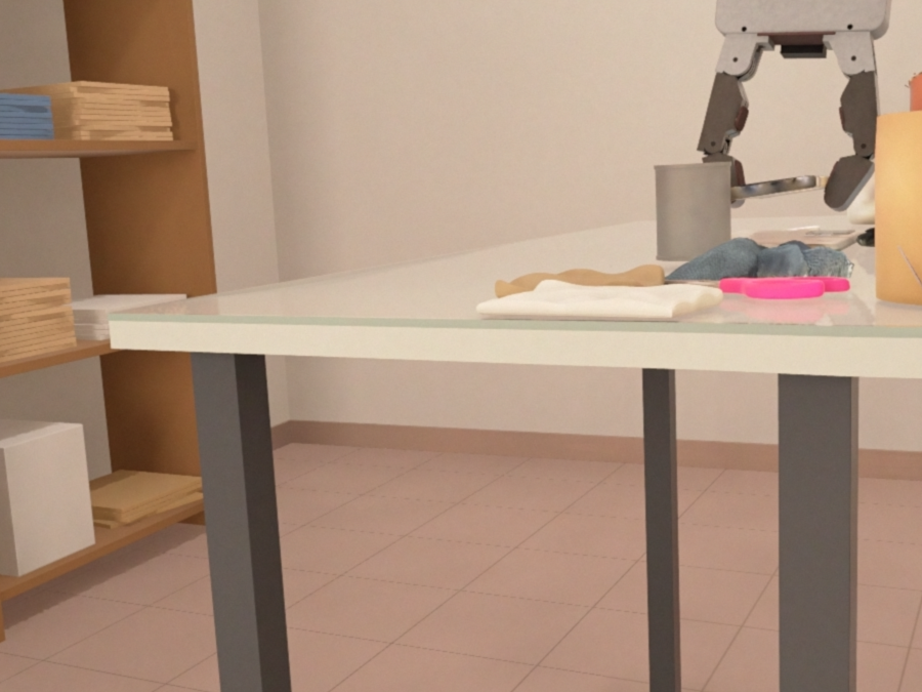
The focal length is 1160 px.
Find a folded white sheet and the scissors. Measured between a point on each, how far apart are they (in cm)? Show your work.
Folded white sheet: at (569, 306), depth ~ 65.8 cm
Scissors: at (780, 291), depth ~ 68.0 cm
Difference across the image ~ 12.6 cm
Depth difference = 68.0 - 65.8 = 2.2 cm
Distance = sqrt(difference across the image**2 + depth difference**2) = sqrt(12.6**2 + 2.2**2) = 12.8 cm
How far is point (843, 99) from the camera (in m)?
1.061
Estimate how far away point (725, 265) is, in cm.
79.2
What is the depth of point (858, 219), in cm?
137.4
